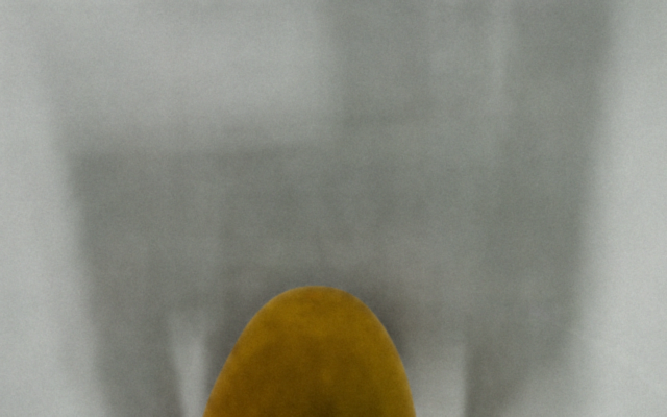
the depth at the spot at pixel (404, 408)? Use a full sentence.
The z-distance from the camera to the spot at pixel (404, 408) is 4.4 inches.
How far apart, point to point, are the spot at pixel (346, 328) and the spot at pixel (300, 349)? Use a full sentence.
Between the spot at pixel (346, 328) and the spot at pixel (300, 349), the distance is 0.4 inches.
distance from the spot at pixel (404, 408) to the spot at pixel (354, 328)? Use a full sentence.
The distance from the spot at pixel (404, 408) to the spot at pixel (354, 328) is 0.7 inches.
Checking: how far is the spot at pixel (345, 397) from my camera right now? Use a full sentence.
The estimated depth of the spot at pixel (345, 397) from the camera is 4.1 inches.
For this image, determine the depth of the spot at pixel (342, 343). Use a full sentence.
In this image, the depth of the spot at pixel (342, 343) is roughly 4.2 inches.
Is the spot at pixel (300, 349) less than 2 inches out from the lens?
no
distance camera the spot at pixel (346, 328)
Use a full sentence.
The depth at the spot at pixel (346, 328) is 4.3 inches.
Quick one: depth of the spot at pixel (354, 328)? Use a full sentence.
Measured from the camera, the spot at pixel (354, 328) is 4.3 inches away.
